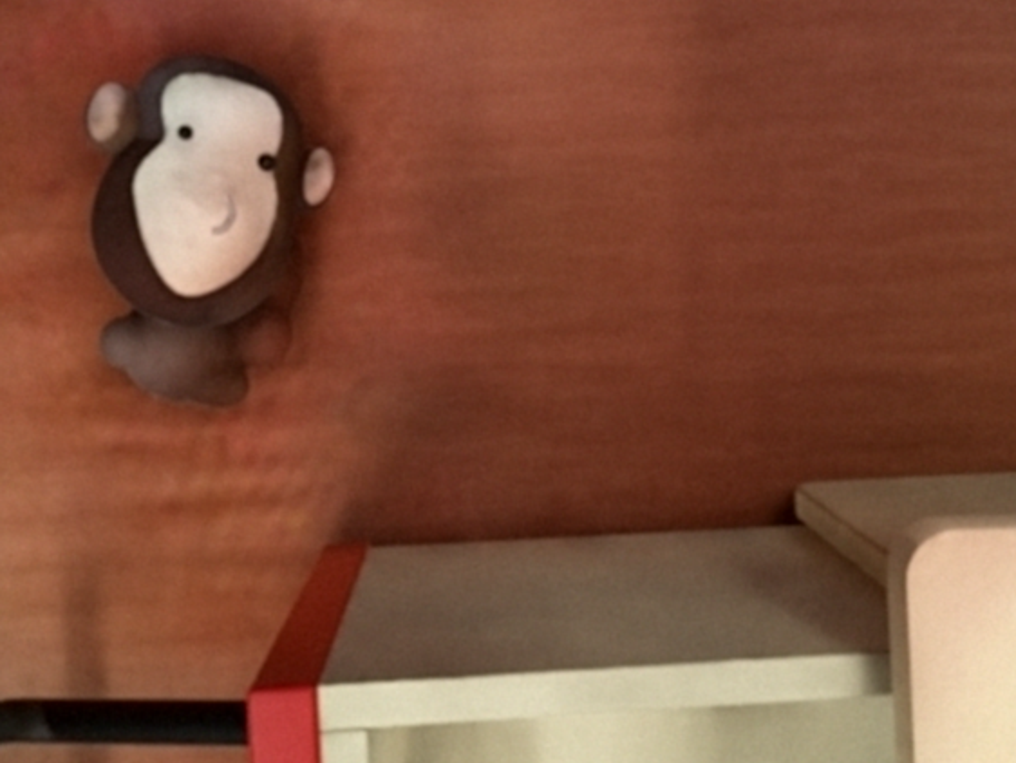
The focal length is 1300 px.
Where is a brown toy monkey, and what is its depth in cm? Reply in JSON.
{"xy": [250, 169], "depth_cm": 22.3}
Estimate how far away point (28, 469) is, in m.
0.25
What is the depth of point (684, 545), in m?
0.24
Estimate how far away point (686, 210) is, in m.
0.26
